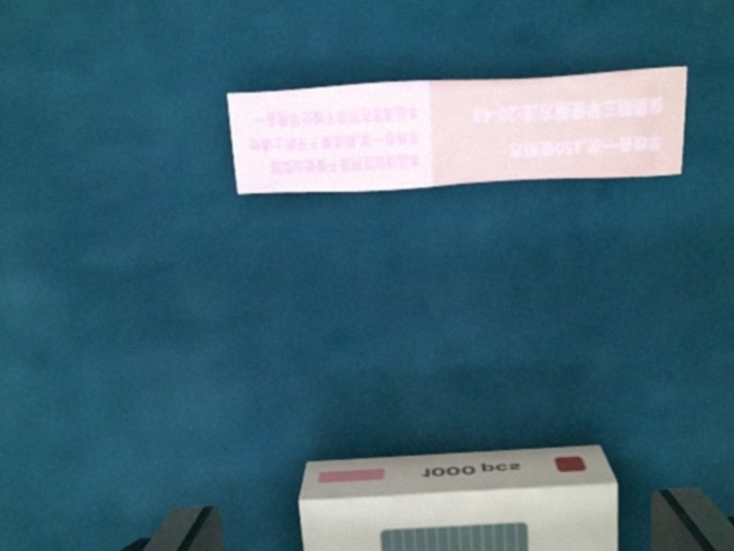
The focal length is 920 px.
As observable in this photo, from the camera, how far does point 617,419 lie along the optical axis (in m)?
0.170

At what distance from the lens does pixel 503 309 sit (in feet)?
0.543

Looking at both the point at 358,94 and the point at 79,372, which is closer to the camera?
the point at 358,94

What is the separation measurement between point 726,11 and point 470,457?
0.293ft

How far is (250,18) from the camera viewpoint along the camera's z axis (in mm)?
153

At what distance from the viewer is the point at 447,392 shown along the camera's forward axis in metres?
0.170

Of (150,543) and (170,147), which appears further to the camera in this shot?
(170,147)

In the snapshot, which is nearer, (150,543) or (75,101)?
(150,543)

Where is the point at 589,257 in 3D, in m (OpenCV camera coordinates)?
(0.039, -0.003, 0.162)

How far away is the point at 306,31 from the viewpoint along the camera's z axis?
0.504 feet

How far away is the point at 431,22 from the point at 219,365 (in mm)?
72

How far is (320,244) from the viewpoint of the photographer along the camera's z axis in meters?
0.163

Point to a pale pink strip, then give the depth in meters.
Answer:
[284, 123], 0.153 meters

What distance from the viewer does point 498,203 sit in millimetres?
160

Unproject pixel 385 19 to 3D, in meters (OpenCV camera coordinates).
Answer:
(0.003, -0.042, 0.153)

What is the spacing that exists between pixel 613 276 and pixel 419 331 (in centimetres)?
3.6

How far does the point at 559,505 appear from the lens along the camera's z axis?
158 millimetres
